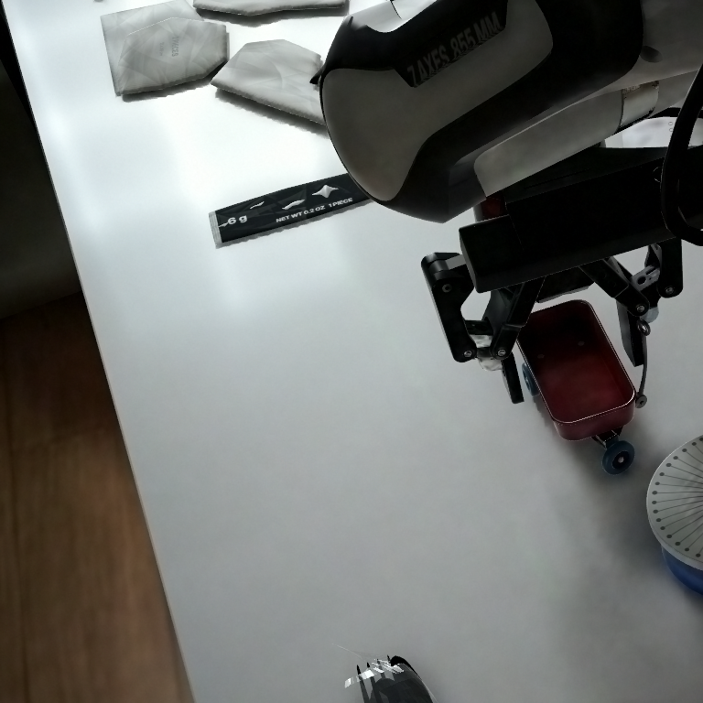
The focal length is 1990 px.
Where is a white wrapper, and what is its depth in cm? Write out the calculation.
Location: (153, 35)
Opposite edges: (108, 56), (225, 33)
Apparent size = √((225 − 108)² + (56 − 33)²) = 119 px
True size ≈ 9.5 cm
Depth = focal length × true size / apparent size = 1990 × 9.5 / 119 = 158.9 cm
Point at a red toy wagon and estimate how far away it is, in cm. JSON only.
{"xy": [572, 379], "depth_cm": 115.0}
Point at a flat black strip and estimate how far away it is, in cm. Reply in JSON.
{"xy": [290, 210], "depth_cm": 135.5}
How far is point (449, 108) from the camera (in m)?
0.792
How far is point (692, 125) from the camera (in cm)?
49.0
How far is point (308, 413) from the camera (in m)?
1.206
